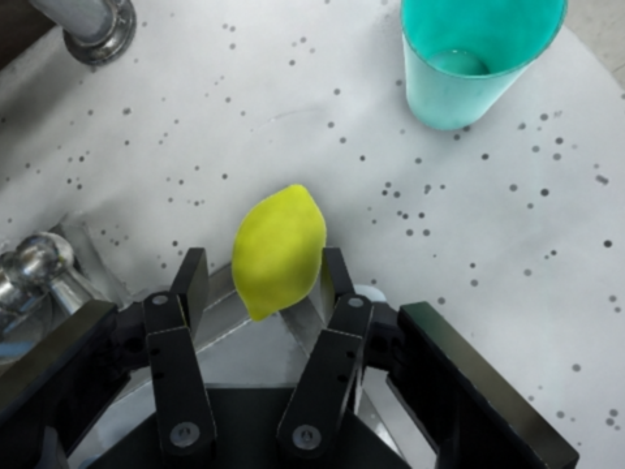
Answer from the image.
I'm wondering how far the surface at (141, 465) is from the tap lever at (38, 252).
4.7in
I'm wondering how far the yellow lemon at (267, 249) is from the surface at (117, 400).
7.6in
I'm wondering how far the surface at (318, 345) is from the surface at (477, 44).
6.1in
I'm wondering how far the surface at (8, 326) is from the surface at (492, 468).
7.4in
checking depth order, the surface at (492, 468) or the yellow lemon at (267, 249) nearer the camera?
the surface at (492, 468)
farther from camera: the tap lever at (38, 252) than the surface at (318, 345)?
yes
